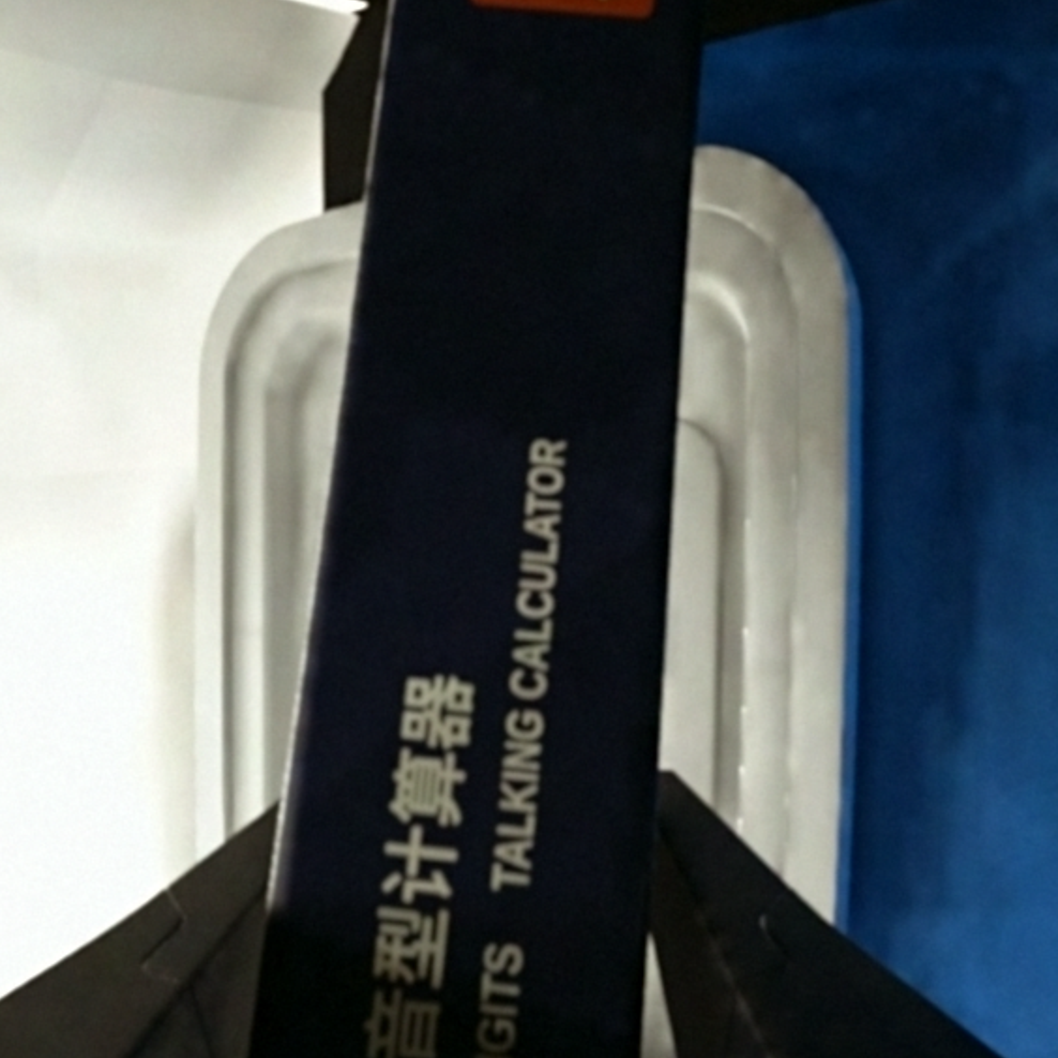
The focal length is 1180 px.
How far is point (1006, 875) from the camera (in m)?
0.289
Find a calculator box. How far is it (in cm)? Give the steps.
Pixel: (423, 1038)
Endpoints: (309, 613), (667, 638)
Size in the image = √((667 - 309)² + (638 - 613)²) = 359 px
True size ≈ 3.9 cm
Distance = focal length × true size / size in the image = 1180 × 3.9 / 359 = 12.8 cm
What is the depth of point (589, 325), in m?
0.135
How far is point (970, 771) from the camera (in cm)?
29.1
